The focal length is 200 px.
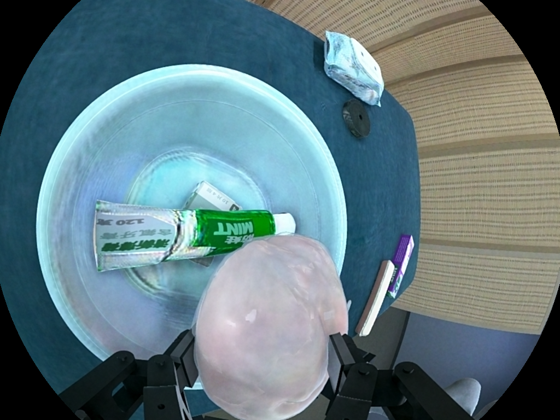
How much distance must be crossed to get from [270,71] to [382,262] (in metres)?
0.483

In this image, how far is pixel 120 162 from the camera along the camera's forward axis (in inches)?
4.96

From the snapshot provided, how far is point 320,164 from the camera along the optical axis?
0.600 feet

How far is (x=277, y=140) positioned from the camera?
18.6cm

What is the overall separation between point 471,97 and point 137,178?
1.391 meters

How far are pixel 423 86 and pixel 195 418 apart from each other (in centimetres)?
172.1

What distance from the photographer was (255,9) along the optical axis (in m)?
0.224

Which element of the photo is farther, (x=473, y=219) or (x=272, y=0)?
(x=473, y=219)

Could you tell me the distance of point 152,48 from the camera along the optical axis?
0.149m

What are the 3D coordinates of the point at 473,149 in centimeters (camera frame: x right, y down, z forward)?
(98.7, -30.9, 64.2)

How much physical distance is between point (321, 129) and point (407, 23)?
0.750m

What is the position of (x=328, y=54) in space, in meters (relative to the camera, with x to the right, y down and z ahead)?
(0.089, -0.285, 0.282)

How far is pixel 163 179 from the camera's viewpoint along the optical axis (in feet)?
0.572

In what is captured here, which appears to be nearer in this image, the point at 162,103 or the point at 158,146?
the point at 162,103

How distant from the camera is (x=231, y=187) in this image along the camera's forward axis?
0.718ft

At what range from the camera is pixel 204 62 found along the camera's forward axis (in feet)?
0.628

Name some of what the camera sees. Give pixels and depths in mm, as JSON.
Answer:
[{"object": "wet wipes pack", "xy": [369, 85], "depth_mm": 331}, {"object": "dark round disc", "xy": [354, 124], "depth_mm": 344}]

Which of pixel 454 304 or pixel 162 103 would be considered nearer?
pixel 162 103
